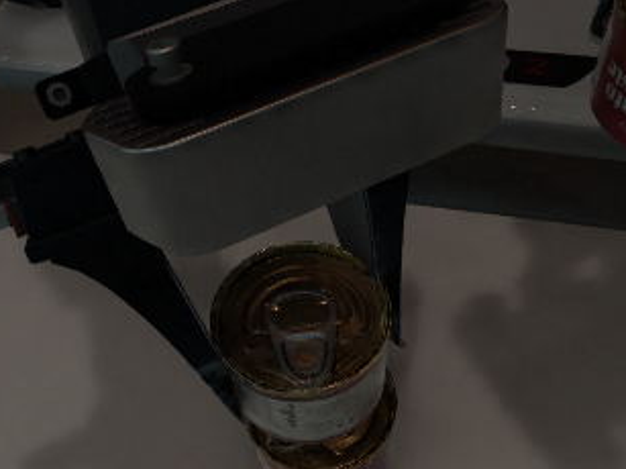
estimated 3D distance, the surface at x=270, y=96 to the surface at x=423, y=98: 2.7 centimeters
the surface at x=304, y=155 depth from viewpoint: 11.8 centimeters
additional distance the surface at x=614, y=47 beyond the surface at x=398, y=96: 8.7 centimeters
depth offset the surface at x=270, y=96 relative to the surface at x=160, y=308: -8.0 centimeters
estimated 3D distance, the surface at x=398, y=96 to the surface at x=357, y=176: 1.5 centimeters
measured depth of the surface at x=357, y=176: 12.5 centimeters
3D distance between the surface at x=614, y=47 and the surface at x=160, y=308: 14.6 centimeters
